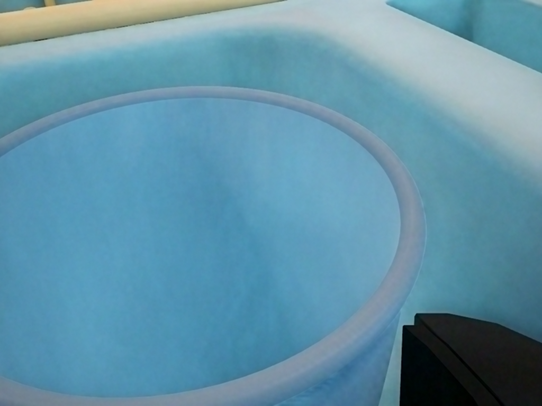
**Question:** For my depth test, please say which of the spot at (364,58) and the spot at (105,214) is the farther object. Answer in a sentence.
**Answer:** The spot at (364,58) is deeper.

**Question:** Please report the distance between the lens and the spot at (62,203). [inches] A rough figure will do. Tell me briefly.
**Answer:** Approximately 3 inches.

**Question:** From the camera, how far is the spot at (455,42) in inches? A rough figure will do. Answer in a sentence.
**Answer:** It's 4 inches away.

**Question:** How far off is the spot at (200,358) from whoever took this picture in inches? A rough figure will do. Tell me briefly.
**Answer:** Estimated at 4 inches.

**Question:** What is the depth value of the spot at (513,186) in inches? A rough figure will do. Tell me briefly.
**Answer:** Approximately 3 inches.

**Question:** How far does the spot at (72,259) lie from the point of view of this shot in inches? A rough figure will do. Answer in a sentence.
**Answer:** That's 3 inches.

